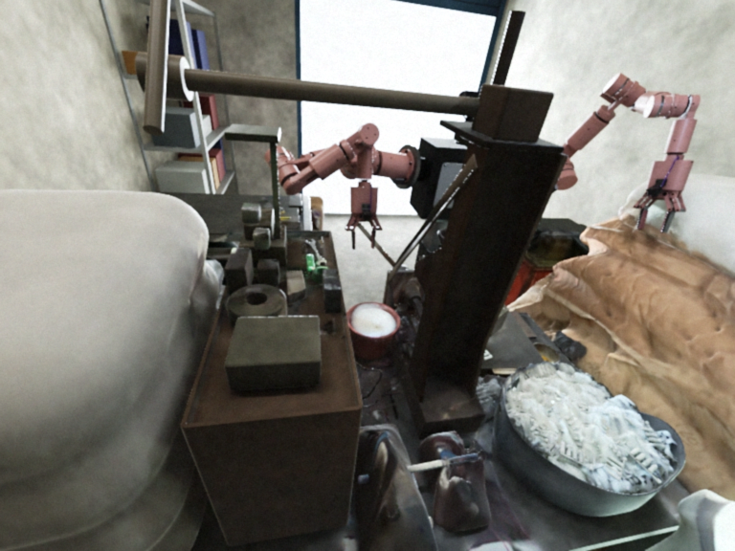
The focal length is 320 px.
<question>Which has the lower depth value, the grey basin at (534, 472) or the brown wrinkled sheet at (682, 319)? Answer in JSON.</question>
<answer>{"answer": "grey basin"}</answer>
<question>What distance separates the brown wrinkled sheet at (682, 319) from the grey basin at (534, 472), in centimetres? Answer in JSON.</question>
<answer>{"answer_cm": 64}</answer>
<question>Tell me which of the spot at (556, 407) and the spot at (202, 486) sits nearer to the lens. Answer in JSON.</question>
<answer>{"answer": "spot at (202, 486)"}</answer>
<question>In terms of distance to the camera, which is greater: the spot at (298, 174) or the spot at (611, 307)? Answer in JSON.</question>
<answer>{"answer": "spot at (611, 307)"}</answer>
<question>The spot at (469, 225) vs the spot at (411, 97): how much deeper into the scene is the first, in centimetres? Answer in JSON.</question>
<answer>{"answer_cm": 11}</answer>
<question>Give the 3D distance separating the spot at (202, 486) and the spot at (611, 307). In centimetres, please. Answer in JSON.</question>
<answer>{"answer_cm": 133}</answer>
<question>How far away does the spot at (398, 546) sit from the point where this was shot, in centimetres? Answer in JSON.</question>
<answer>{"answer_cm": 60}</answer>
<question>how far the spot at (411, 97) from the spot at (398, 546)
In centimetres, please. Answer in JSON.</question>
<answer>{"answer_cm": 83}</answer>
